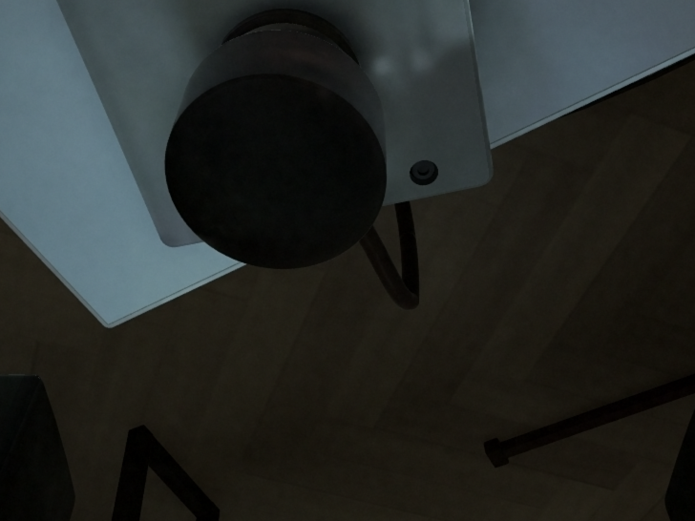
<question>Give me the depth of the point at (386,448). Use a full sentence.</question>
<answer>The point at (386,448) lies at roughly 1.39 metres from the camera.</answer>
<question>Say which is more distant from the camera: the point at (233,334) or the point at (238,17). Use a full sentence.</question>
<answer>Of the pair the point at (233,334) and the point at (238,17), the one farther out is the point at (233,334).</answer>
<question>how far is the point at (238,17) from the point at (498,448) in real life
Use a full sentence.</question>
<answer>Between the point at (498,448) and the point at (238,17), the distance is 1.27 metres.</answer>
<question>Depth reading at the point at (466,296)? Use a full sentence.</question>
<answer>The z-distance from the camera to the point at (466,296) is 1.20 metres.</answer>
